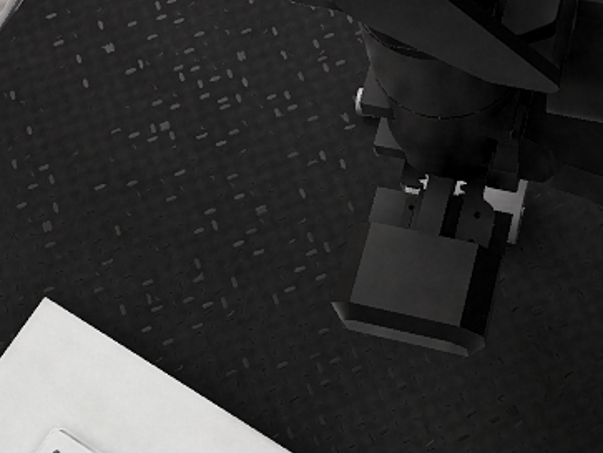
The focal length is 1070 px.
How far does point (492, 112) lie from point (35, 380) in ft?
0.970

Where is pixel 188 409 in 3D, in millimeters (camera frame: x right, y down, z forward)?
(-54, 89, 543)

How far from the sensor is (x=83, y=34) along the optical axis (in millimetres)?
625

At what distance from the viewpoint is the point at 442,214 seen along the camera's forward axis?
425 mm

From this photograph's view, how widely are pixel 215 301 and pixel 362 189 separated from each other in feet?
0.314

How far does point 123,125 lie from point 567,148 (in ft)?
0.951

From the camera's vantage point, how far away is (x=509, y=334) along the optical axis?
1.748 ft

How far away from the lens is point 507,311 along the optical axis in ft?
1.760

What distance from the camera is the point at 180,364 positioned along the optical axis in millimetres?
558

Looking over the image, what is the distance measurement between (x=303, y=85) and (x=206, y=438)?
19.5 centimetres

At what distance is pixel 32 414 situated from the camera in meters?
0.556

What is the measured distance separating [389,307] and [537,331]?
14.7 centimetres

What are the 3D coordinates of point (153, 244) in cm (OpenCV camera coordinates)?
(-7.7, 0.9, 57.9)

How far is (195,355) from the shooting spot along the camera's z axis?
0.558 m

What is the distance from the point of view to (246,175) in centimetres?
58.2

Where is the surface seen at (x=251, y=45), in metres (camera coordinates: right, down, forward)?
(-0.028, -0.103, 0.605)

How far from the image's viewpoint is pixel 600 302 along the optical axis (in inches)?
20.84
